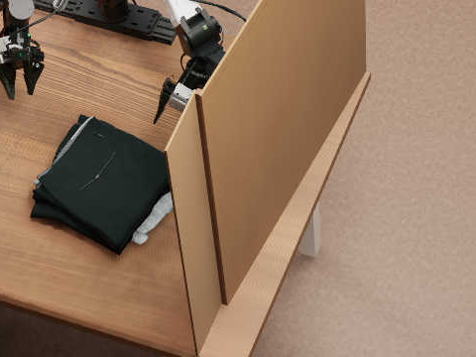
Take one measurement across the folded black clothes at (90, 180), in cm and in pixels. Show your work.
Physical size: about 25.0 cm
Edges: (52, 161), (151, 211)
Size in pixels = sqrt((151 - 52)^2 + (211 - 161)^2) = 111 px
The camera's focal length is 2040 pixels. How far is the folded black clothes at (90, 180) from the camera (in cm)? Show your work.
Depth = focal length * physical size / size in pixels = 2040 * 25.0 / 111 = 459.5 cm
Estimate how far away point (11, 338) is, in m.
5.240
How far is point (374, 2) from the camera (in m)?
5.763
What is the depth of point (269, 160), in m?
4.272
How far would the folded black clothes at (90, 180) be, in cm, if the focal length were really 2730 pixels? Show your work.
Depth = focal length * physical size / size in pixels = 2730 * 25.0 / 111 = 614.9 cm
